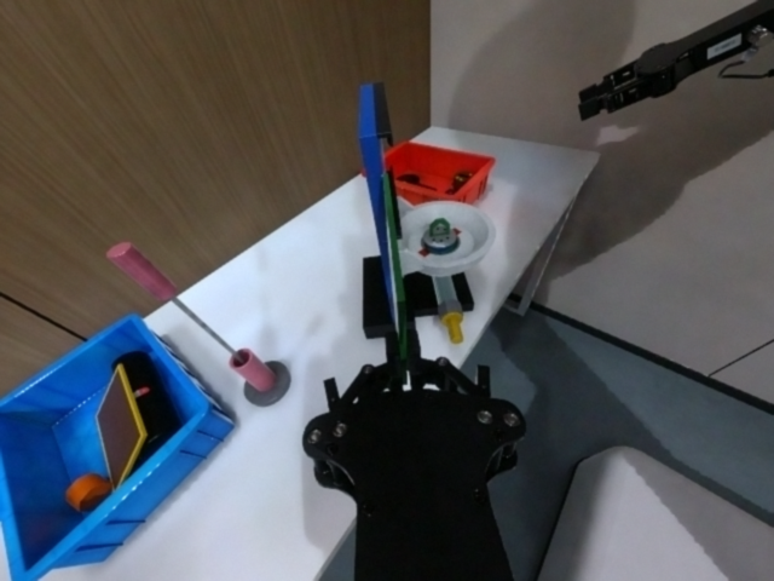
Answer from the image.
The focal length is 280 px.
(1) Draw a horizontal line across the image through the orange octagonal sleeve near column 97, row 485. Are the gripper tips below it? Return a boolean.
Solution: False.
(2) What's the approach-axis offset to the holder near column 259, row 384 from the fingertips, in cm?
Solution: 11.8 centimetres.
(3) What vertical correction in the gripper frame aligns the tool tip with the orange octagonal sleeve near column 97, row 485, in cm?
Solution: 22.7 centimetres down.
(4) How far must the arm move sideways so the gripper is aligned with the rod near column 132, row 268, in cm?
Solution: 19.7 centimetres to the left.
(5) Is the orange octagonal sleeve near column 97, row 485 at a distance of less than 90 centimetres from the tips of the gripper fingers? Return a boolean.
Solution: True
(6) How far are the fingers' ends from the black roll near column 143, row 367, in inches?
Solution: 16.4 inches.
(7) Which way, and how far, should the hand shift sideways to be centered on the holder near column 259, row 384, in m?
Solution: 0.169 metres to the left.
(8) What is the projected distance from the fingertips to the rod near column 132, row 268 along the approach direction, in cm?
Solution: 5.9 centimetres.
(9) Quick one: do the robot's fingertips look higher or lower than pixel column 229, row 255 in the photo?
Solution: Lower.
